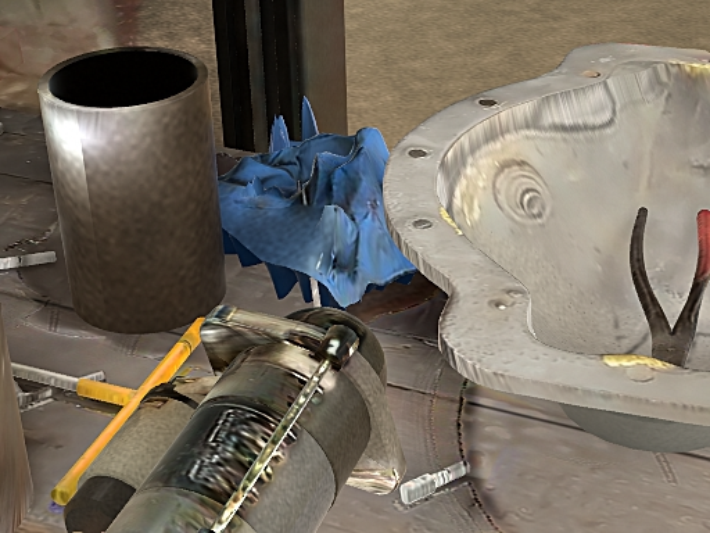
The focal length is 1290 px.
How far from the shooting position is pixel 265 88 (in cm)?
130.7

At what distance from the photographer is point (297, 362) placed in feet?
1.914

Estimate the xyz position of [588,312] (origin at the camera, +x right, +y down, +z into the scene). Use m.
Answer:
(0.127, 0.025, 0.699)

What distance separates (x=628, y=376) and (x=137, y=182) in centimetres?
31.8

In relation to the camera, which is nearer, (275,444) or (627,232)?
(275,444)

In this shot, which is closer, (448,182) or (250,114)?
(448,182)

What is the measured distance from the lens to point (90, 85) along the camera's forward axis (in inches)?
29.87

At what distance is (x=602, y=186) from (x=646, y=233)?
0.121 feet

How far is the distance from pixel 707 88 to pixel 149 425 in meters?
0.385

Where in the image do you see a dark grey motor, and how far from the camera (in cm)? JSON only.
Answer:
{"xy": [194, 451], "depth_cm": 53.9}

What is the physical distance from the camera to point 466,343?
0.517 meters

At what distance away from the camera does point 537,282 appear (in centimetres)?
68.9

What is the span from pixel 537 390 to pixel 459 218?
187 mm

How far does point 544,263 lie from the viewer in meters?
0.695

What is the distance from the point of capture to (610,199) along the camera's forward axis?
74.2cm

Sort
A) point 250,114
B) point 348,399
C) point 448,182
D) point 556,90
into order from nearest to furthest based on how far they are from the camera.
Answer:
point 348,399 → point 448,182 → point 556,90 → point 250,114

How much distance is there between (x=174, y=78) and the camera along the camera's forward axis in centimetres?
75.9

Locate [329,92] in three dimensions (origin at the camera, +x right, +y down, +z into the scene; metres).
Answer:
(-0.027, -0.181, 1.340)

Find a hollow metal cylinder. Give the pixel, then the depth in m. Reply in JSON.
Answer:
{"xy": [133, 254], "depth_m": 0.726}

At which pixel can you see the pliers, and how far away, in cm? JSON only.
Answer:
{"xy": [666, 350], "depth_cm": 61.4}
